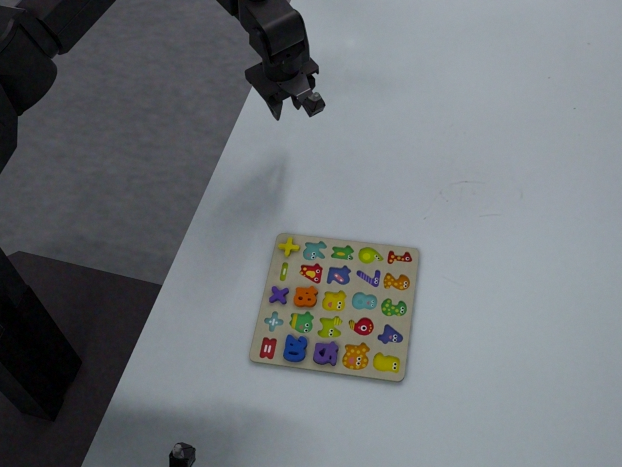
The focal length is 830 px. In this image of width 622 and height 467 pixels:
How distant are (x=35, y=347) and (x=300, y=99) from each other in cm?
82.4

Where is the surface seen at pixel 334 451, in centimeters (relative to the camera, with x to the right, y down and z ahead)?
(3.2, 29.8, 113.1)

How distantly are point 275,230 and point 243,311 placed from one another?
0.501 feet

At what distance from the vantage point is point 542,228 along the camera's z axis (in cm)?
130.8

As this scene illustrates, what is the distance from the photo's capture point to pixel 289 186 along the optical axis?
4.530 ft

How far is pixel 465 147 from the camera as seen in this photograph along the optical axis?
55.28 inches

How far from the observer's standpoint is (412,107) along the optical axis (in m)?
1.459

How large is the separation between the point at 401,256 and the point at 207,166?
4.088 ft

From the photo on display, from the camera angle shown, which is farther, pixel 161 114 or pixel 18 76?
pixel 161 114

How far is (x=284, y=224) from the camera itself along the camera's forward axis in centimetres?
133.9

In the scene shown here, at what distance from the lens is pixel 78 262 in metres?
2.273

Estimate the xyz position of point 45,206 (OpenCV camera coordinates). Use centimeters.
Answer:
(-76.7, -7.8, 238.4)

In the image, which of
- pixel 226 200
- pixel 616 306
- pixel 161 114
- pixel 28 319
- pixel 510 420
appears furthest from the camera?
pixel 161 114

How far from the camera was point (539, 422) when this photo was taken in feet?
3.729

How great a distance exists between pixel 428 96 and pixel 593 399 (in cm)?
60.3

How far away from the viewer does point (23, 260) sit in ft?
6.571

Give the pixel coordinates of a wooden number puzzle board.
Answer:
[372,282]
